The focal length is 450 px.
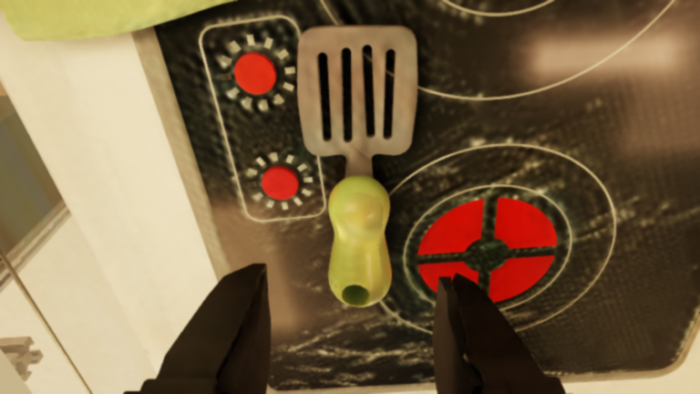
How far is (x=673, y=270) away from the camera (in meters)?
0.171

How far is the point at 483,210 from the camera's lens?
0.158 m

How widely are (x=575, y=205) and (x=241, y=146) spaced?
4.49 inches

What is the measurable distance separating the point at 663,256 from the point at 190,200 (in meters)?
0.172

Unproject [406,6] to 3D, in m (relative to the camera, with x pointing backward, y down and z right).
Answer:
(-0.122, -0.051, 0.015)

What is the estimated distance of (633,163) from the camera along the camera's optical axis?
5.79 inches

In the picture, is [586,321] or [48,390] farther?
[48,390]

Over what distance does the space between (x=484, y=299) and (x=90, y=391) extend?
0.495ft

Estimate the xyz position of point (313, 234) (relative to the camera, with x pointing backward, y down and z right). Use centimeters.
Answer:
(-16.4, 1.4, -1.3)

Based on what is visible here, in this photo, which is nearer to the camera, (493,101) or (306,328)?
(493,101)

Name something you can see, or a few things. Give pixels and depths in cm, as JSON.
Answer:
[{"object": "spatula", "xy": [351, 206], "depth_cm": 13.5}]

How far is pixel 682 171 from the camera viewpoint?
149 millimetres

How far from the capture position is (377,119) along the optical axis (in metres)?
0.135

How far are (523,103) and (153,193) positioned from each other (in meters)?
0.127

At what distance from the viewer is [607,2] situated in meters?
0.121

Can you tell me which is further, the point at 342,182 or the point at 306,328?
the point at 306,328

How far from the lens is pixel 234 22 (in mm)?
125

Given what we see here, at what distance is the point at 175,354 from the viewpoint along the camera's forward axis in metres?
0.091
